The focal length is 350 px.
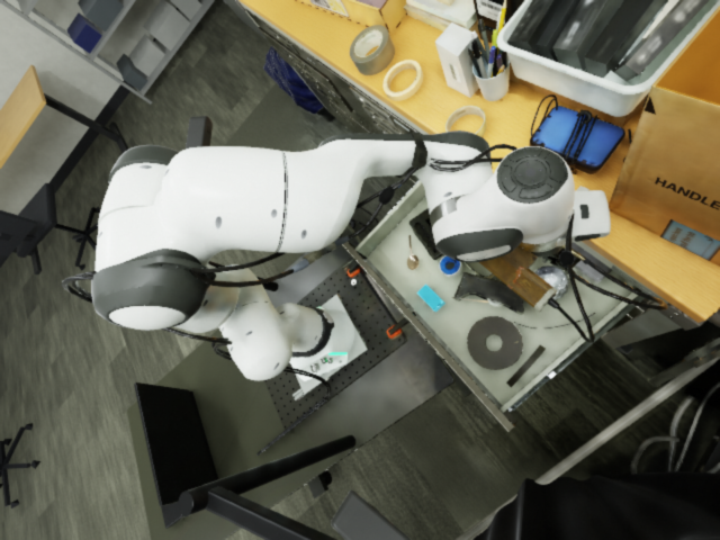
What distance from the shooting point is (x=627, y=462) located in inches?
48.73

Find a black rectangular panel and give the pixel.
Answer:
(163, 438)

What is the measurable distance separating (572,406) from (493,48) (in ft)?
4.29

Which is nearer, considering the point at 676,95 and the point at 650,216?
the point at 676,95

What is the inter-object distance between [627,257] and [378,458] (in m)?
1.43

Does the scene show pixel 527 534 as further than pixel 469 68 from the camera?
Yes

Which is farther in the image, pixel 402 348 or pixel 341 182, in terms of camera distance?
pixel 402 348

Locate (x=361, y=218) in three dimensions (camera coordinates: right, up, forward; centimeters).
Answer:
(1.0, 29.3, 200.2)

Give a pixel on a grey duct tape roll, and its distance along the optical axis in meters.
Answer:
(374,37), 0.930 meters

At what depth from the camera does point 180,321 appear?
0.38m

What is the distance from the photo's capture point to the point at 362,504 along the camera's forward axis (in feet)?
1.12

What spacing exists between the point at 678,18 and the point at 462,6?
0.44m

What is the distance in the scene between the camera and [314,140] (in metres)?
2.33

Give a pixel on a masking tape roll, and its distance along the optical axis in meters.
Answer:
(399, 68), 0.886 meters

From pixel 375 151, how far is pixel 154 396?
3.389 ft

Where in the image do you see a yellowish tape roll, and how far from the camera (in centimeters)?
(476, 109), 75.2 centimeters

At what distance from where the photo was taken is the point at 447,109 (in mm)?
808

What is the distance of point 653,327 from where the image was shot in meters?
0.72

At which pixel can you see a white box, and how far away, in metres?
(448,43), 0.699 metres

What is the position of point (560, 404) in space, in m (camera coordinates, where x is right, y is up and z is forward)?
(0.784, -0.525, 1.366)

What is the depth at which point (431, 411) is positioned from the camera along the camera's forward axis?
1.58 metres

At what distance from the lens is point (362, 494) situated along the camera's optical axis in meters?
1.62
